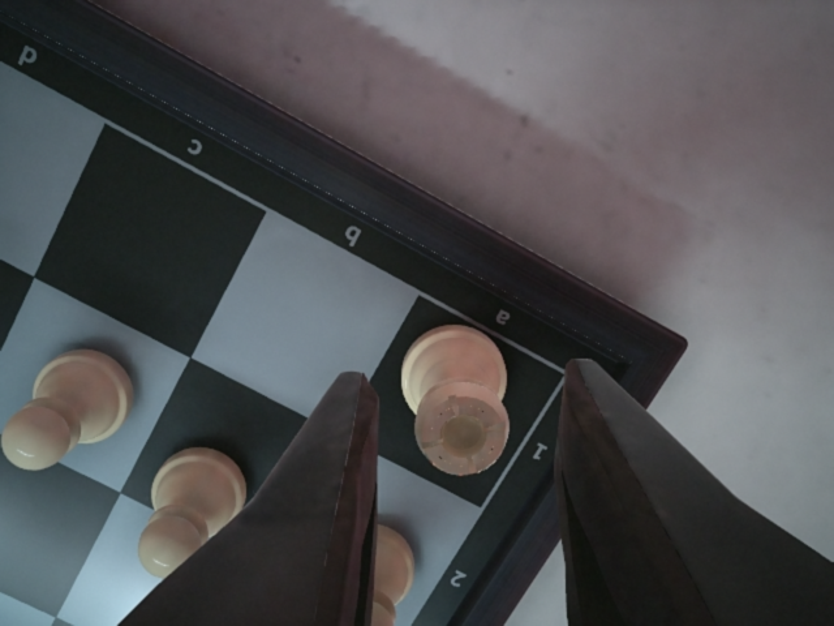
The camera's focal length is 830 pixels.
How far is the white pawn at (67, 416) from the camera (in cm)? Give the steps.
Real size ≈ 1.3 cm
Edge pixels: (43, 367), (80, 443)
Apparent size = √((80 - 43)² + (443 - 367)²) = 85 px
Depth = focal length × real size / apparent size = 830 × 1.3 / 85 = 12.7 cm
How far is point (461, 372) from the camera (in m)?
0.121
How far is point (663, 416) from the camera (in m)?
0.159
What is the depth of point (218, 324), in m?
0.133
